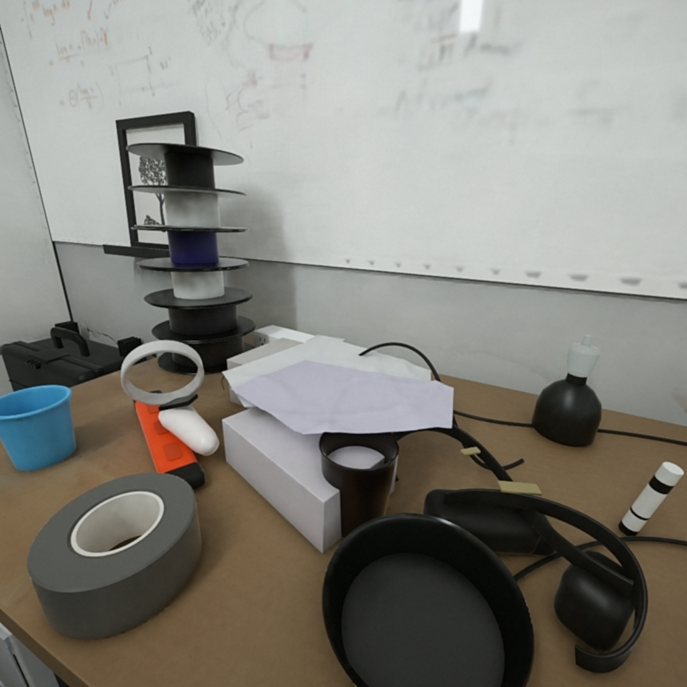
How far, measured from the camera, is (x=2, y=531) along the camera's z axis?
0.315 meters

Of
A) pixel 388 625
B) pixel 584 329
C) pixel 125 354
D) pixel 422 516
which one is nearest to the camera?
pixel 388 625

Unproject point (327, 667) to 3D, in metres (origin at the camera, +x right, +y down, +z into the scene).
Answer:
(-0.011, 0.217, 0.227)

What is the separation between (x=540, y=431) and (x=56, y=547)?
0.551 meters

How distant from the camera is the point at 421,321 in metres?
0.699

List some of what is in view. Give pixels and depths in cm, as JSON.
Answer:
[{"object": "grey tape roll", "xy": [80, 563], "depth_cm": 23.6}, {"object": "pale lavender sheet", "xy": [297, 403], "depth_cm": 37.8}, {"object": "black headset", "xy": [605, 602], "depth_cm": 22.5}, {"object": "black bottle", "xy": [576, 410], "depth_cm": 45.2}, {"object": "filament spool", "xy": [191, 289], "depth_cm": 64.0}]

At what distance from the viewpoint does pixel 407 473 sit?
1.337 feet

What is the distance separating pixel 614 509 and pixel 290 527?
13.65 inches

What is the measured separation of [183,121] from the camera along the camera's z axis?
2.552 feet

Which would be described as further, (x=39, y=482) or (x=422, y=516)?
(x=39, y=482)

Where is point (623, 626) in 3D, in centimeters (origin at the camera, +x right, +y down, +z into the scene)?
(18.5, 18.7, 22.3)

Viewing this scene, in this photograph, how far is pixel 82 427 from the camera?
474 mm

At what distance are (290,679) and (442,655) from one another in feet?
0.335

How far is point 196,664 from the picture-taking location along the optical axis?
0.226 metres

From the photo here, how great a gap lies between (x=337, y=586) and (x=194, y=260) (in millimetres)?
572

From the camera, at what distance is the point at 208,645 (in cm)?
23.6

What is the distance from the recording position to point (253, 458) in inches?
14.13

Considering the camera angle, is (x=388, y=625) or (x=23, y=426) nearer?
(x=388, y=625)
